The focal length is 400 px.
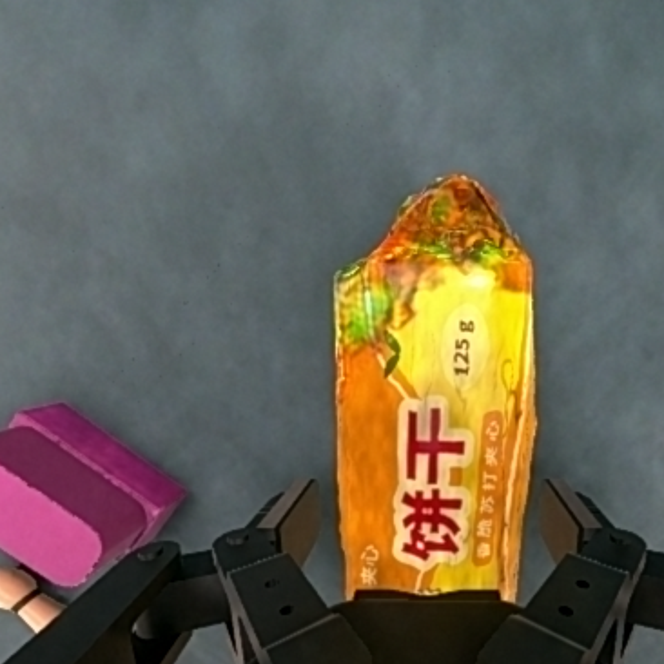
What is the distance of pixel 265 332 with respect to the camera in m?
0.172

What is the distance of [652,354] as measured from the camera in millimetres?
131

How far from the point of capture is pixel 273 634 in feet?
0.196

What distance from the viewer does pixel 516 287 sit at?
94 mm

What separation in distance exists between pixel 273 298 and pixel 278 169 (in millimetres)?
46

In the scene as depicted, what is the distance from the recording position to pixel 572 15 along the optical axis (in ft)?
0.461

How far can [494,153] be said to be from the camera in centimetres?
14.8

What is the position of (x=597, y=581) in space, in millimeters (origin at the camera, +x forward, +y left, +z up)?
(57, -51, -48)

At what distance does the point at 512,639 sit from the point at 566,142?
0.518 ft

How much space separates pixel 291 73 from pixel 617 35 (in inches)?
4.41

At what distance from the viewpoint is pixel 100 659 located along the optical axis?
0.073 metres

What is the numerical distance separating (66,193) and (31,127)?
0.023 m

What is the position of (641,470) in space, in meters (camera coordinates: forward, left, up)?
(0.131, -0.132, -0.059)

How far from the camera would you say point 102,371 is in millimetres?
190
